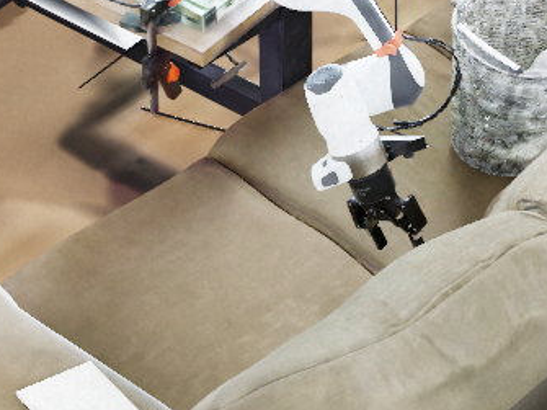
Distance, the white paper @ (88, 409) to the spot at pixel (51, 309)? 0.51 m.
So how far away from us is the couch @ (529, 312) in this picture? 2.52 m.
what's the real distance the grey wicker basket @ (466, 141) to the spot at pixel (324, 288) 0.43 m.
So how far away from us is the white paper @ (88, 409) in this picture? 2.55 m.
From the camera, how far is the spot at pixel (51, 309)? 3.03 m.
